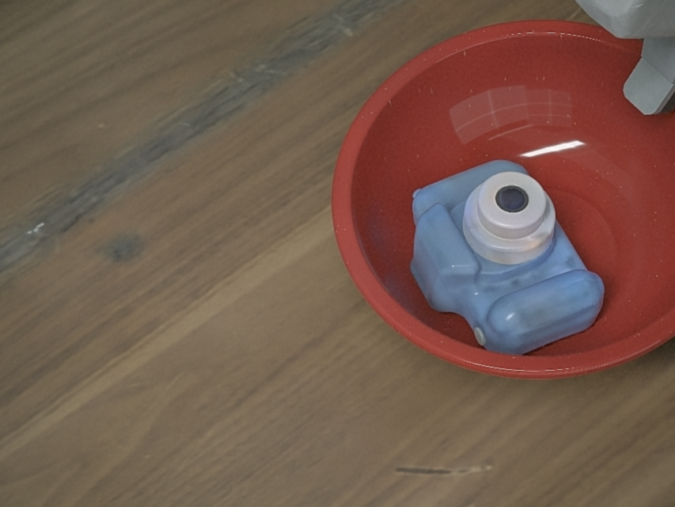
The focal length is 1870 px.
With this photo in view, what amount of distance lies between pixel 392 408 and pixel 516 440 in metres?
0.052

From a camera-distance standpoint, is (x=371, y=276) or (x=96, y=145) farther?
(x=96, y=145)

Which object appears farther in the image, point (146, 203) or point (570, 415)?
point (146, 203)

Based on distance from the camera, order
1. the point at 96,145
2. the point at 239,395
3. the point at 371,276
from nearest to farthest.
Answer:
1. the point at 371,276
2. the point at 239,395
3. the point at 96,145

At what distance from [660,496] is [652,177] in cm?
13.3

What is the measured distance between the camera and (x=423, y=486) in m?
0.745

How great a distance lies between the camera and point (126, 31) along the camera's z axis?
86.6 cm

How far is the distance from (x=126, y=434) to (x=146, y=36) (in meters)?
0.199

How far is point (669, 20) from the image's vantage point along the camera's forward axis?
66.5 cm

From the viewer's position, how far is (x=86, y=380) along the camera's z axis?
782 millimetres

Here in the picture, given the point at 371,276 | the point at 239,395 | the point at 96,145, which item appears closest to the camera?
the point at 371,276

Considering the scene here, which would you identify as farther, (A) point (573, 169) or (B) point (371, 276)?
(A) point (573, 169)

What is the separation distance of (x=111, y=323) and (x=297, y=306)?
0.260 ft

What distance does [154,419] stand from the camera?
0.770 meters

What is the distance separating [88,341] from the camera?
0.791 m

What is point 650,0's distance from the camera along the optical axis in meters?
0.645

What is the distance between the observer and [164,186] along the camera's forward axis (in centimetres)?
82.4

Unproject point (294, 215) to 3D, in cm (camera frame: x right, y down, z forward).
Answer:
(-1.9, -1.6, 81.0)

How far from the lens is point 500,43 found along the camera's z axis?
0.766 m

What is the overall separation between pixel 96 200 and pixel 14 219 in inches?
1.46

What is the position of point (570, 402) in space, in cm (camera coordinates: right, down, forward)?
(9.4, 6.0, 75.6)

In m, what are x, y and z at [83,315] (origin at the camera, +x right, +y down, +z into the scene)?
(-0.108, 0.026, 0.797)

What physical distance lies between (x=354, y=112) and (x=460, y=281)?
128mm
